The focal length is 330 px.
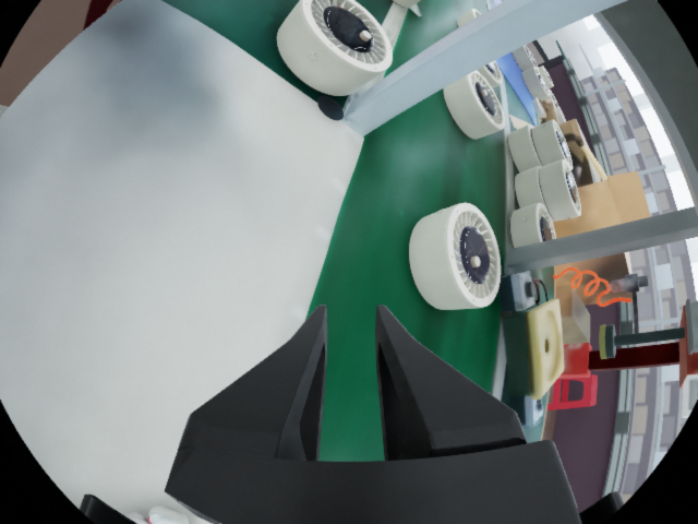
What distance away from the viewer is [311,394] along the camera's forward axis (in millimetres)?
106

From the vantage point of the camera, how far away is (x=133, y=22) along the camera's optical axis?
23.2 cm

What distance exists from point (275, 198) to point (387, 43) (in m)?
0.271

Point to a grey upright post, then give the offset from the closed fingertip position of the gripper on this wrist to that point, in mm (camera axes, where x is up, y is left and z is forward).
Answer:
(514, 25), offset (230, -145, 90)

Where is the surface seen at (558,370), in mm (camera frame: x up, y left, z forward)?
(-238, -460, 606)

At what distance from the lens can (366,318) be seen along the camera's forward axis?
1.218ft

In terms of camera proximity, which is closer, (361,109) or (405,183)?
(361,109)

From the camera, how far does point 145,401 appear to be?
0.209 m

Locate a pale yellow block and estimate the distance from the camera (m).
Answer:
(533, 355), 0.527 m

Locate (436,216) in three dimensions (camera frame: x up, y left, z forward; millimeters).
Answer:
(59, -114, 420)

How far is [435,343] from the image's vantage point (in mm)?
442

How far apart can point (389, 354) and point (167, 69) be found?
331mm

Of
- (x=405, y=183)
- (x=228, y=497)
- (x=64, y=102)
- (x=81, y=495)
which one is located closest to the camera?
(x=228, y=497)

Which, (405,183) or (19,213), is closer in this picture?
(19,213)

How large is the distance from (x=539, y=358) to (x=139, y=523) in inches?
24.72

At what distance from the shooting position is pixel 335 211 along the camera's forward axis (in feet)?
1.183

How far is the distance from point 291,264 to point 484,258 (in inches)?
10.53

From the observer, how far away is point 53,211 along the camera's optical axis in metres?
0.184

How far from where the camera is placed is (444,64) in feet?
0.927
